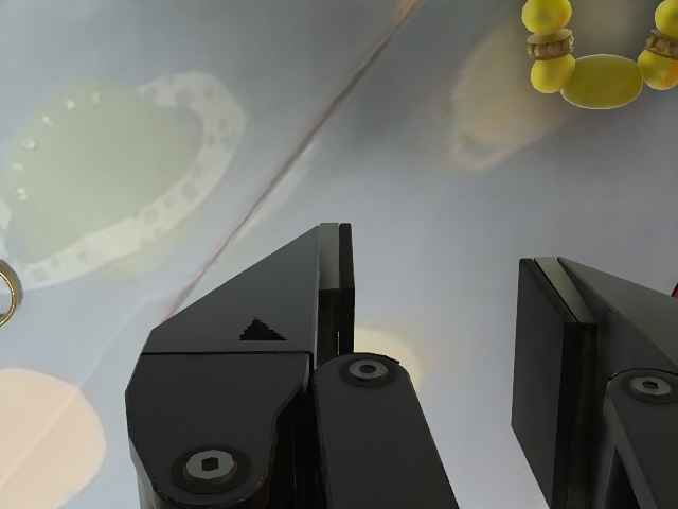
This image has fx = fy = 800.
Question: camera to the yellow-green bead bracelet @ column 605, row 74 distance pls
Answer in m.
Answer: About 0.151 m.

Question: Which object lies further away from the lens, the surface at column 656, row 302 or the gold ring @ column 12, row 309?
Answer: I think the gold ring @ column 12, row 309.

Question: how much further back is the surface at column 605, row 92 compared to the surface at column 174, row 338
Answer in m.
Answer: Roughly 0.083 m farther from the camera.

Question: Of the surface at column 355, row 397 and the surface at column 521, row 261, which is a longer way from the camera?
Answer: The surface at column 521, row 261.

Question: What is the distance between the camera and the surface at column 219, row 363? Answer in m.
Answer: Estimated at 0.064 m.

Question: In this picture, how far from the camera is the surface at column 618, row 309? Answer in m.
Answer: 0.082 m from the camera.

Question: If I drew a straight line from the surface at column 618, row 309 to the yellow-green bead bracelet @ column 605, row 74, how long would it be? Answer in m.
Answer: Around 0.082 m, point to point.

